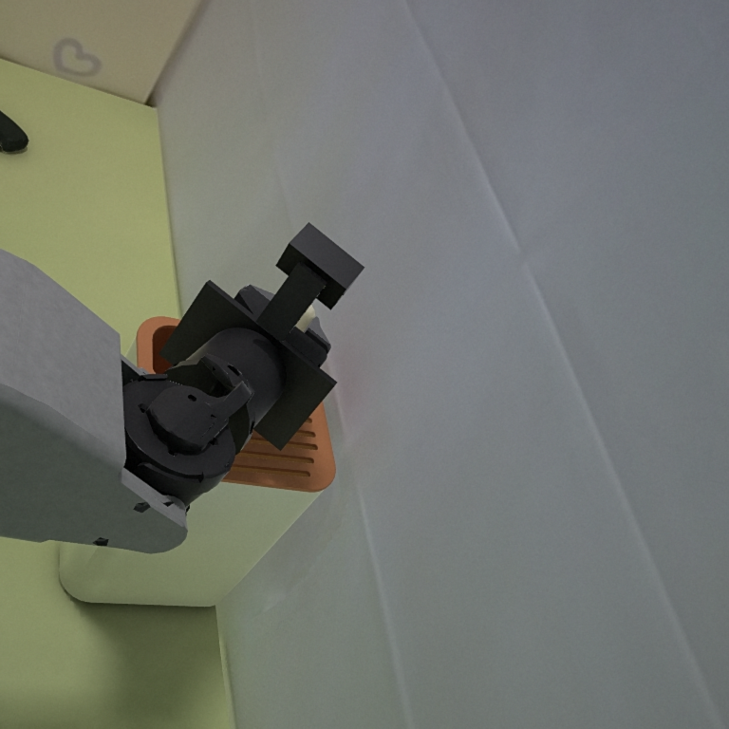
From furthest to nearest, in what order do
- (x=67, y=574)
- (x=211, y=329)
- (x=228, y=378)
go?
(x=67, y=574) > (x=211, y=329) > (x=228, y=378)

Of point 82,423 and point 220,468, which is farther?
point 220,468

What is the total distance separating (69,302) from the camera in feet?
1.261

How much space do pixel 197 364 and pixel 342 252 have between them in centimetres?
10.6

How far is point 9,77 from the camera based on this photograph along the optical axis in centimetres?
99.9

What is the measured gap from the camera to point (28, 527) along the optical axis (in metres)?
0.367

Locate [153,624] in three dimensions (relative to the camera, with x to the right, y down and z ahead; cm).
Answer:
(-17.0, 20.9, 66.9)

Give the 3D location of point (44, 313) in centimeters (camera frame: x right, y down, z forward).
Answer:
(-13.9, -2.2, 36.1)

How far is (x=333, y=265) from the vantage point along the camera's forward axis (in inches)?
18.83

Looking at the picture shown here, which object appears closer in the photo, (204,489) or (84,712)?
(204,489)

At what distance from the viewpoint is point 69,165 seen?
0.957m

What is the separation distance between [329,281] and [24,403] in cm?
20.3

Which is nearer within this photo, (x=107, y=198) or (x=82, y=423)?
(x=82, y=423)

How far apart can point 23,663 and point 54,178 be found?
0.546 m

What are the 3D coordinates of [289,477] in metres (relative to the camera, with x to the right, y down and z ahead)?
(-0.052, 0.078, 0.575)

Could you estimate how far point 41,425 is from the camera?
32.7 cm

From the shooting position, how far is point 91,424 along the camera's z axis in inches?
13.63

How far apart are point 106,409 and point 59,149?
2.303 ft

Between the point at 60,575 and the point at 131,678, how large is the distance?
0.097m

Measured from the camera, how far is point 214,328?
0.524 meters

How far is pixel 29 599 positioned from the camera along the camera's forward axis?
63.1cm

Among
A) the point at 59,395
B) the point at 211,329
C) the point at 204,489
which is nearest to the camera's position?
the point at 59,395

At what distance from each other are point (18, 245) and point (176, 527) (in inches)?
21.96
